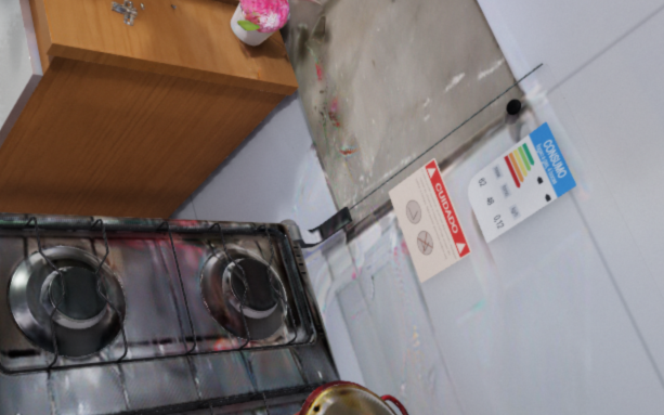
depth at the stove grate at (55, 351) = 81 centimetres
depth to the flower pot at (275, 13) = 116 centimetres
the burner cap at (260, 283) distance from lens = 105 centimetres
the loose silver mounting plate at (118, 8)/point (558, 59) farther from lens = the loose silver mounting plate at (118, 8)
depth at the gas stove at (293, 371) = 103 centimetres
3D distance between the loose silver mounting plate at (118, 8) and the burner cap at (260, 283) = 45 centimetres
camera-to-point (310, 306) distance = 111 centimetres
